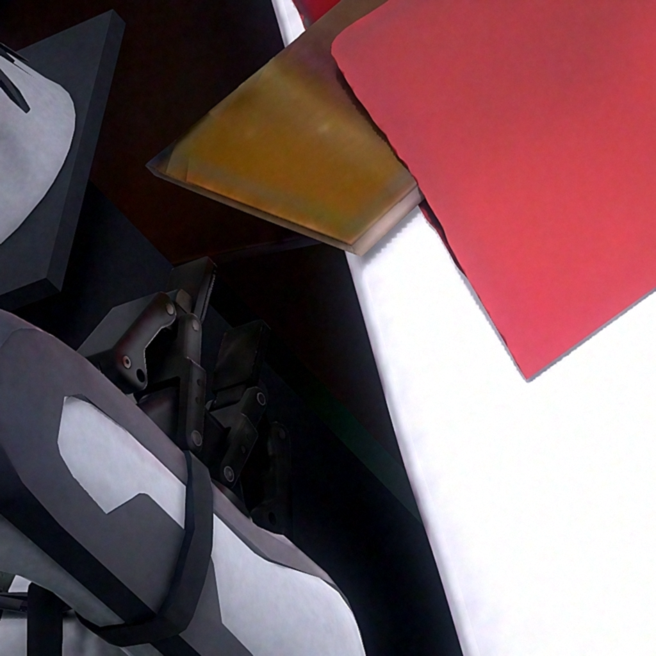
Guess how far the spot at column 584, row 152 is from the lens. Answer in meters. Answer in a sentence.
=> In camera coordinates, the spot at column 584, row 152 has a depth of 1.11 m.
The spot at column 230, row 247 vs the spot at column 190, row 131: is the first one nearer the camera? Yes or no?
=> No
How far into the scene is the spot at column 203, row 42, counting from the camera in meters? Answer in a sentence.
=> From where the picture was taken, the spot at column 203, row 42 is about 1.80 m away.
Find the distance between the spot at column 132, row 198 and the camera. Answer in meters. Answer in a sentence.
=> The spot at column 132, row 198 sits 1.76 m from the camera.
